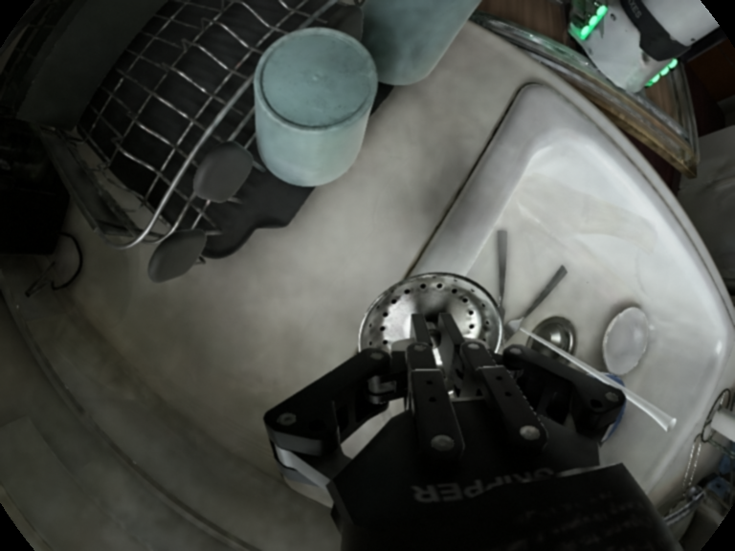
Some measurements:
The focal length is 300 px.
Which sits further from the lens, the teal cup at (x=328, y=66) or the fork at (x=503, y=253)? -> The fork, I'd say.
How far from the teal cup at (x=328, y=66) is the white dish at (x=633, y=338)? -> About 68.5 cm apart.
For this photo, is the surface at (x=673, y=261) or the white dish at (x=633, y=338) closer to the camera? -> Pretty sure it's the surface at (x=673, y=261).
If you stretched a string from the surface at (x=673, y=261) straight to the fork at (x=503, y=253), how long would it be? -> About 27.7 cm.
